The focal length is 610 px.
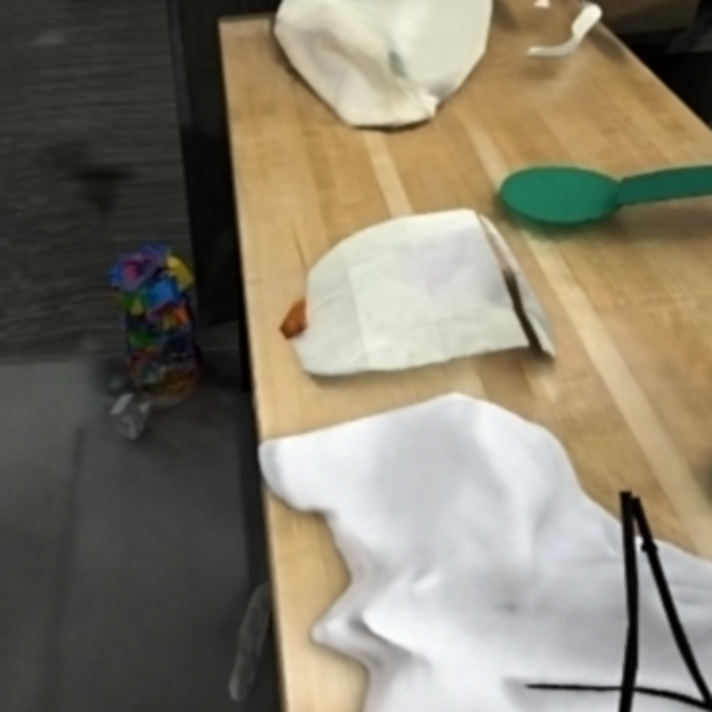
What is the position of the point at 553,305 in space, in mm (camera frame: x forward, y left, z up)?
(675, -173, 46)

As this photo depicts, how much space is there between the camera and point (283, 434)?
1.731 feet

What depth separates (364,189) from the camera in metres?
0.78

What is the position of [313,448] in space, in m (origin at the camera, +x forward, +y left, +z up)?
(0.488, 0.044, -0.076)

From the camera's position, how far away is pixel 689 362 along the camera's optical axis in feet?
2.11

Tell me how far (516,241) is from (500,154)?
0.17 meters

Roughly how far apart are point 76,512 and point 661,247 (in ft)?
4.53

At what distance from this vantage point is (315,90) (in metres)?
0.93

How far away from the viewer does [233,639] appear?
134.0cm

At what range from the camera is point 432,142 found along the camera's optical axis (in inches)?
33.72

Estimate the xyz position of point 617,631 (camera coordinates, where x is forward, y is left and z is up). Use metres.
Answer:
(0.402, -0.140, -0.164)

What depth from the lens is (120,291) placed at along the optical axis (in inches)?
57.86

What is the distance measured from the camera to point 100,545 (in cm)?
142.1

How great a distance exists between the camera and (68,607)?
4.288ft

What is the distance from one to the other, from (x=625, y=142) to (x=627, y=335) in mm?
343
